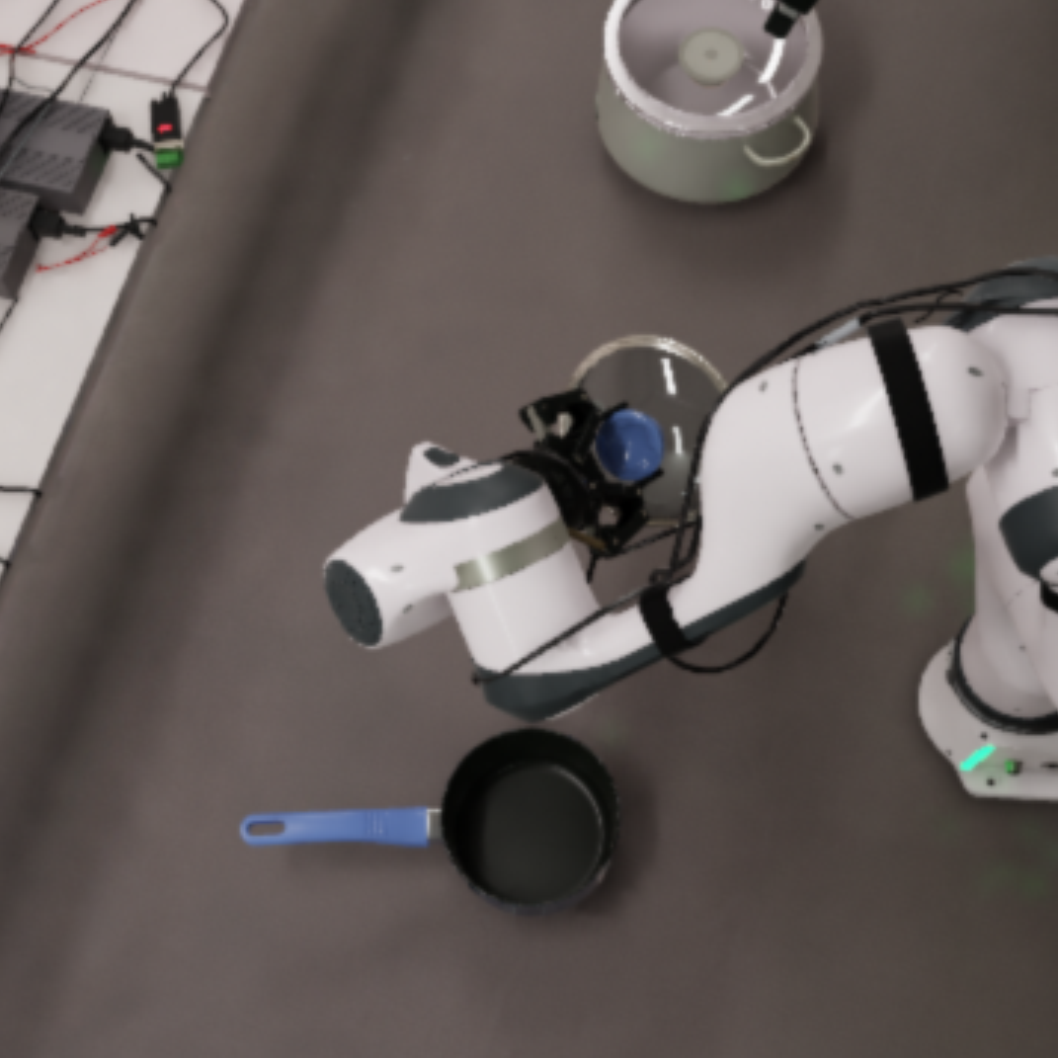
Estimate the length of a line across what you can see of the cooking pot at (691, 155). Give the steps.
True span ~ 24.6 cm
Opposite edges: (599, 128), (811, 142)
Span in pixels = sqrt((811 - 599)**2 + (142 - 128)**2) = 212 px
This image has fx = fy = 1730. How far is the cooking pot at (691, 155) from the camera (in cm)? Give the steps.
Distance from the camera = focal length * true span / span in pixels = 1730 * 24.6 / 212 = 200.7 cm
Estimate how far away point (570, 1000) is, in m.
1.609
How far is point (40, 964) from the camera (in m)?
1.636
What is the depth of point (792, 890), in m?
1.646
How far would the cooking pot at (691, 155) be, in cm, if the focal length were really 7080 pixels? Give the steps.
Distance from the camera = focal length * true span / span in pixels = 7080 * 24.6 / 212 = 821.5 cm
